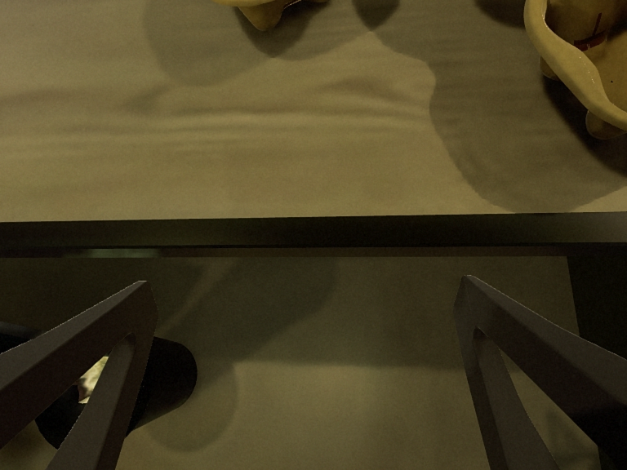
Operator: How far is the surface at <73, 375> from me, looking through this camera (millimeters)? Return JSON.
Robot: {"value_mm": 78}
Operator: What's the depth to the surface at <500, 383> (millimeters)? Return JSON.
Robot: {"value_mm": 96}
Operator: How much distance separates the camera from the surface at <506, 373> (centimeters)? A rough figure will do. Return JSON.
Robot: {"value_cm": 10}
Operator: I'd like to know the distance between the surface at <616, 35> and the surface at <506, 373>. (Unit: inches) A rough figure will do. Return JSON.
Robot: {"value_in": 9}
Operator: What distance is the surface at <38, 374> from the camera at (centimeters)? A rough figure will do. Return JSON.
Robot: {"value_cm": 7}
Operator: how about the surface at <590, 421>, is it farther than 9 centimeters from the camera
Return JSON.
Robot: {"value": false}
